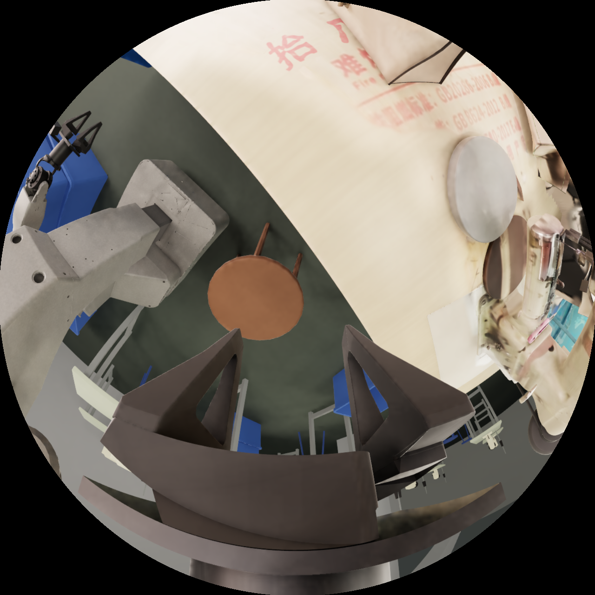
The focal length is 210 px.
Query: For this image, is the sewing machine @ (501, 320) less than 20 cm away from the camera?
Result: No
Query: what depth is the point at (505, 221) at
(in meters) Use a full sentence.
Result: The estimated depth of the point at (505, 221) from the camera is 0.22 m.
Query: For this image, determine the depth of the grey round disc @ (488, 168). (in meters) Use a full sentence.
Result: The camera is separated from the grey round disc @ (488, 168) by 0.18 m.
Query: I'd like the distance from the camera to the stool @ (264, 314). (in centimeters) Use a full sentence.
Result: The stool @ (264, 314) appears at a camera distance of 68 cm.
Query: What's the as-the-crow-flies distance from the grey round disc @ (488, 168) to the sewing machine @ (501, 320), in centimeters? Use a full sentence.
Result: The distance of the grey round disc @ (488, 168) from the sewing machine @ (501, 320) is about 33 cm.
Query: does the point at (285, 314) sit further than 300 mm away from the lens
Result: Yes
